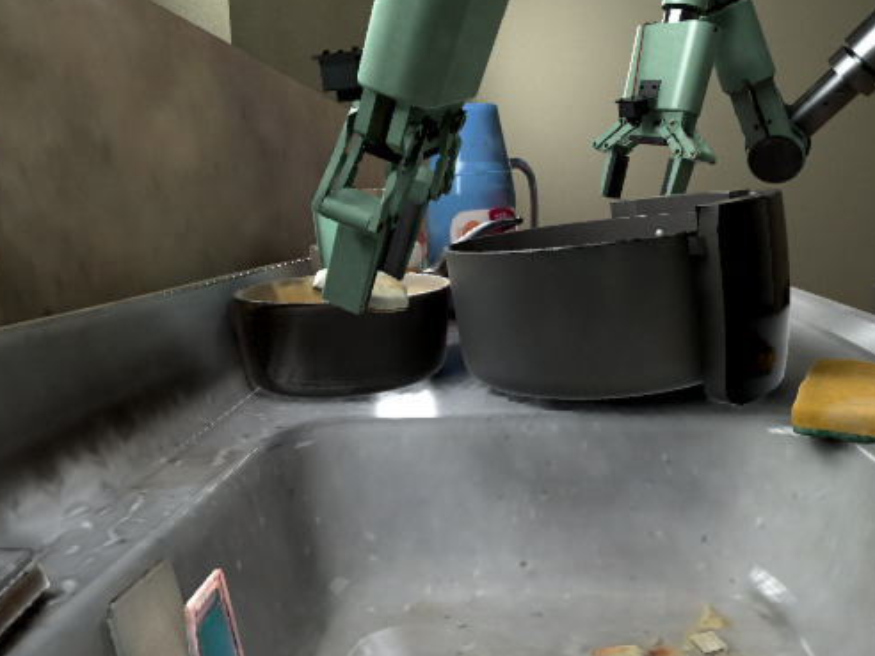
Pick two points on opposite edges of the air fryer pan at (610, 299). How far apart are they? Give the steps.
Actual size: about 22.0 cm
Edges: (457, 320), (789, 292)
Apparent size = sqrt((789 - 457)^2 + (320 - 292)^2) = 333 px
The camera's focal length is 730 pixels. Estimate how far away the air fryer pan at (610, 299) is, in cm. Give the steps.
Depth = focal length * actual size / apparent size = 730 * 22.0 / 333 = 48.2 cm
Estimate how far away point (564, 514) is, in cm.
44.3
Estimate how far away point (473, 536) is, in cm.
44.6
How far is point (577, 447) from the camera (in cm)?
45.1
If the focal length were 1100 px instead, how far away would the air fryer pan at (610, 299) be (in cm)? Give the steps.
Depth = focal length * actual size / apparent size = 1100 * 22.0 / 333 = 72.7 cm
